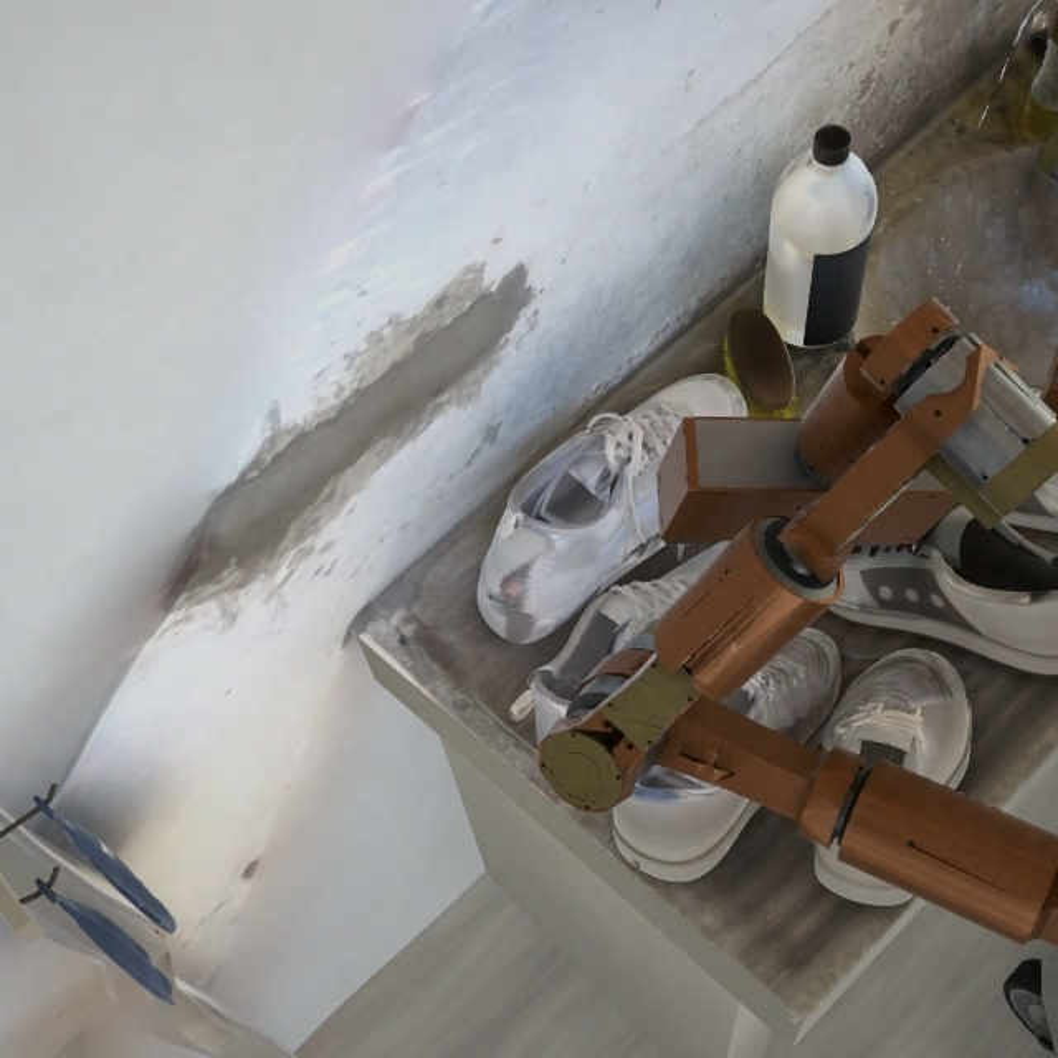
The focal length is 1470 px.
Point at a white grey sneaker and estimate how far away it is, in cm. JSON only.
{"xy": [571, 538], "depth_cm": 122.5}
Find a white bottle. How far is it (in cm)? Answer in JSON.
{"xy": [819, 200], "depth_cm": 127.8}
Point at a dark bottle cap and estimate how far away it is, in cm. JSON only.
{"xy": [829, 146], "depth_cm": 124.8}
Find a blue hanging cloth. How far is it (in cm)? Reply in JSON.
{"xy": [96, 923], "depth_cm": 105.3}
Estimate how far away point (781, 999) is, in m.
1.138
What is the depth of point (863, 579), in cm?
130.6
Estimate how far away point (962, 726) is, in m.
1.206
